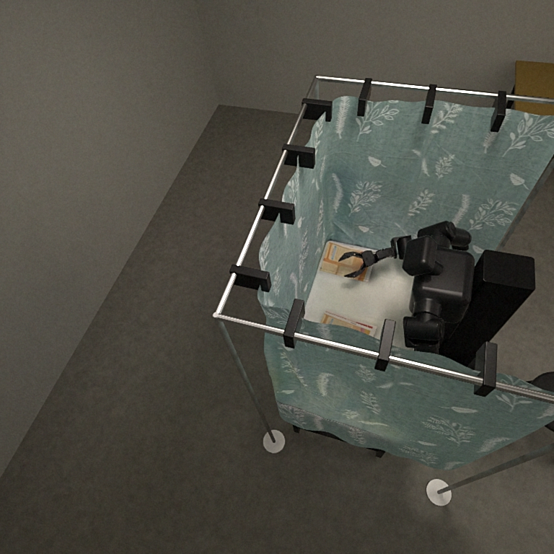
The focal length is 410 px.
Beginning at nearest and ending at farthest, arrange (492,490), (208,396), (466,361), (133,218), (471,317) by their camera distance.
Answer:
1. (471,317)
2. (466,361)
3. (492,490)
4. (208,396)
5. (133,218)

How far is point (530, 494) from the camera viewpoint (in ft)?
7.501

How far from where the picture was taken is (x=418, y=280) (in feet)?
5.406

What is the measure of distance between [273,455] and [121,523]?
0.940 meters

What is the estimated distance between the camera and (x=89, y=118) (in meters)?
2.667

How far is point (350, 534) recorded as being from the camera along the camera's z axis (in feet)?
7.415

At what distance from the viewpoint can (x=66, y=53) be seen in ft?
7.843

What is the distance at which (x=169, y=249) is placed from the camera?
342.0 cm

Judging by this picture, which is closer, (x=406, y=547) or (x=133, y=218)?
(x=406, y=547)

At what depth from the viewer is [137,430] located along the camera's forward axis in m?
2.657

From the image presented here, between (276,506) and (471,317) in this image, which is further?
(276,506)

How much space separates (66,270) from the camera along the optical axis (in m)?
2.748

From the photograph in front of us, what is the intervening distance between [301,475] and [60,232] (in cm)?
210.8

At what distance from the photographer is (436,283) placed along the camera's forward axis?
5.309 ft

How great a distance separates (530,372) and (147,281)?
9.070 feet

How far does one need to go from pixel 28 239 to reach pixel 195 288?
1175 millimetres

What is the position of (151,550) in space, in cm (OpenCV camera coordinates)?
(-69.3, 151.6, 229.8)

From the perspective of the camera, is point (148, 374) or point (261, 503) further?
point (148, 374)

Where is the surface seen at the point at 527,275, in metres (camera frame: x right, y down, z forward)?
(0.913, -0.004, 1.511)

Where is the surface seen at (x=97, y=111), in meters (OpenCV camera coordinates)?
(-1.180, -1.086, 2.721)

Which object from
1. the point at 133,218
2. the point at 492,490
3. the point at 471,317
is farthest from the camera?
the point at 133,218

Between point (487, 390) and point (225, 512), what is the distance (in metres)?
1.934

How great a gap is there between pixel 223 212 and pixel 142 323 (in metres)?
1.169
